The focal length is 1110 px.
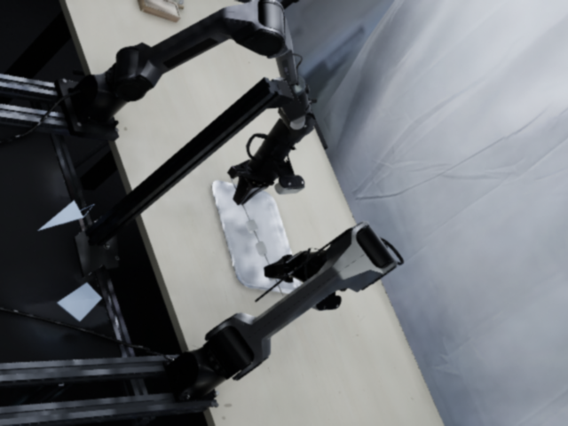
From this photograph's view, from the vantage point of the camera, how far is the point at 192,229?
88.06 inches

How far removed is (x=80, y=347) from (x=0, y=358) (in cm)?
16.5

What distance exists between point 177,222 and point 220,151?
287mm

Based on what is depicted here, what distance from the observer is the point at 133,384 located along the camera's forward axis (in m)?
1.931

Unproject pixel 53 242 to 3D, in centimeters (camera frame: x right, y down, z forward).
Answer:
(-41.3, 5.3, 197.3)

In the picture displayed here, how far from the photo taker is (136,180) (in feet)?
7.200

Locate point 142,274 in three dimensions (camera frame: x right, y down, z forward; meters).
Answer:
(-0.410, 0.179, 3.192)

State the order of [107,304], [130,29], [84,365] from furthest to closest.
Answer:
1. [130,29]
2. [107,304]
3. [84,365]

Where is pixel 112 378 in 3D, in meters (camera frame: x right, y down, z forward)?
(-0.295, 0.284, 1.891)

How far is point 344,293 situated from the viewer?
2494 millimetres

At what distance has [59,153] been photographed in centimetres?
211.3

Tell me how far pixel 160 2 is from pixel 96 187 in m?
0.828

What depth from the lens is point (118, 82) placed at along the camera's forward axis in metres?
2.070

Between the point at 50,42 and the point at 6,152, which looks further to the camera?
the point at 50,42

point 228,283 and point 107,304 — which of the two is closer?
point 107,304

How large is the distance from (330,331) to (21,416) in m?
0.851

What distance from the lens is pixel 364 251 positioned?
6.074ft

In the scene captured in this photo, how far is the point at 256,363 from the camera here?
1.876 meters

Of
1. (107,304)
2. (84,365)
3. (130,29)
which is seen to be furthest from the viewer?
(130,29)

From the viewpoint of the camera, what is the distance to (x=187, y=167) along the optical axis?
1866 mm

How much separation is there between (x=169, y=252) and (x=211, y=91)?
20.86 inches

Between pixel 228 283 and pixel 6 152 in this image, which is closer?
pixel 6 152

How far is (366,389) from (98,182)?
1.190 m
